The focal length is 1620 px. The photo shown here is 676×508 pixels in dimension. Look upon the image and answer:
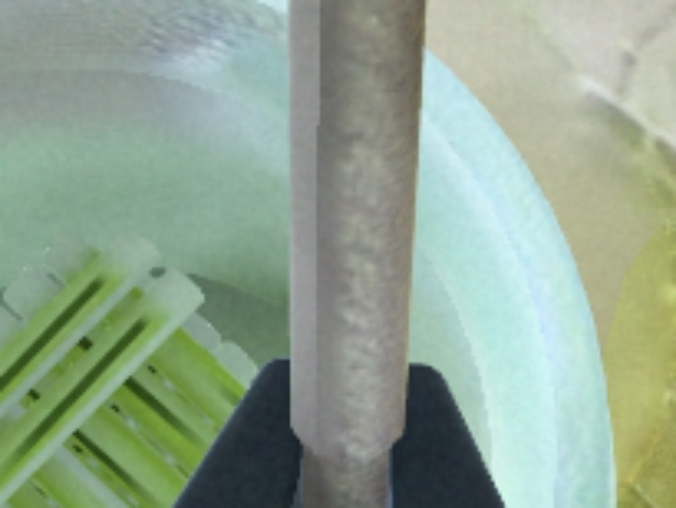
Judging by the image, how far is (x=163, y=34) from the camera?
16.6 centimetres

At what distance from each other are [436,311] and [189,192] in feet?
0.155

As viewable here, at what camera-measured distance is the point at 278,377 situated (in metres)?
0.104

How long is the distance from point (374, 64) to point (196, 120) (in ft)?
0.444

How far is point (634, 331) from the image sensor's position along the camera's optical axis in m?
0.282

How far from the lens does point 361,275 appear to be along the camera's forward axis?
8.6 cm

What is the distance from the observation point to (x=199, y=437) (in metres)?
0.228

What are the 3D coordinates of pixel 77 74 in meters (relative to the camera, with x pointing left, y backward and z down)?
(0.032, -0.200, -0.022)

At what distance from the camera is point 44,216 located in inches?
9.92

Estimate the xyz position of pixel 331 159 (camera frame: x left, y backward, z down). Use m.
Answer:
(0.000, -0.081, -0.005)

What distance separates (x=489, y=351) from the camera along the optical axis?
16.2 cm

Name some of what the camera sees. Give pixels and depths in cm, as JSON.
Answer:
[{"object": "thin rod", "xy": [370, 24], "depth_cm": 7.6}]

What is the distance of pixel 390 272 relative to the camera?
0.087 m
